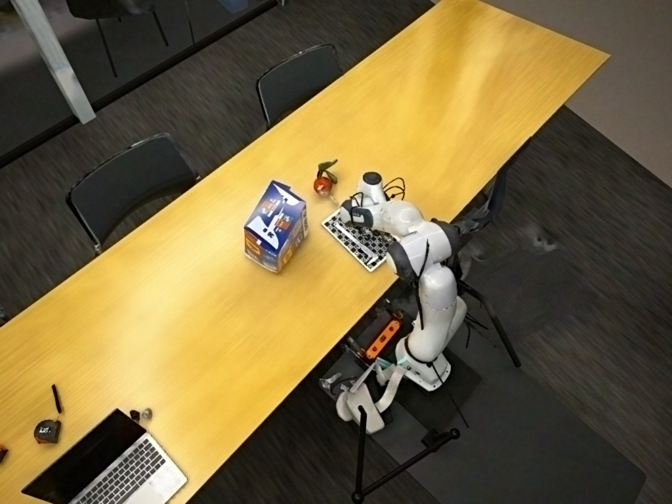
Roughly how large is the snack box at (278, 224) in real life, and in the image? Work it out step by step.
Real size: about 30.5 cm
Endpoints: (256, 262), (296, 195)
Apparent size = sqrt((296 - 256)^2 + (262 - 195)^2) = 78 px
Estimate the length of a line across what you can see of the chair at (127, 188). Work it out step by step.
Real size: about 49.2 cm
Endpoints: (80, 223), (181, 148)
Apparent size = sqrt((181 - 80)^2 + (223 - 148)^2) = 126 px
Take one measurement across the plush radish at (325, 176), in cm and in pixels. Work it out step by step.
Real size: about 14.9 cm
Endpoints: (325, 196), (326, 161)
Apparent size = sqrt((326 - 325)^2 + (196 - 161)^2) = 35 px
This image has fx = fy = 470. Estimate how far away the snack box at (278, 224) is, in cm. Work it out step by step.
Depth = focal length * real size / apparent size = 470 * 30.5 / 78 = 183.8 cm
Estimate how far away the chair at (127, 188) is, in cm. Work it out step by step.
Depth = focal length * real size / apparent size = 470 * 49.2 / 126 = 183.5 cm
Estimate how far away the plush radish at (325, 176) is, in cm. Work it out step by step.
Depth = focal length * real size / apparent size = 470 * 14.9 / 35 = 200.1 cm
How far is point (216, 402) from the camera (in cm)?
165.2
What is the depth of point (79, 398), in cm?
161.6
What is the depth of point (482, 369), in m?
1.91
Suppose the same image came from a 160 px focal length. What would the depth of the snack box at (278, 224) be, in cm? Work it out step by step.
Depth = focal length * real size / apparent size = 160 * 30.5 / 78 = 62.6 cm
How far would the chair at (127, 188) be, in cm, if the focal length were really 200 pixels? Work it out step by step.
Depth = focal length * real size / apparent size = 200 * 49.2 / 126 = 78.1 cm
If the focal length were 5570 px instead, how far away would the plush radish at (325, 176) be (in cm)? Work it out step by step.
Depth = focal length * real size / apparent size = 5570 * 14.9 / 35 = 2371.2 cm
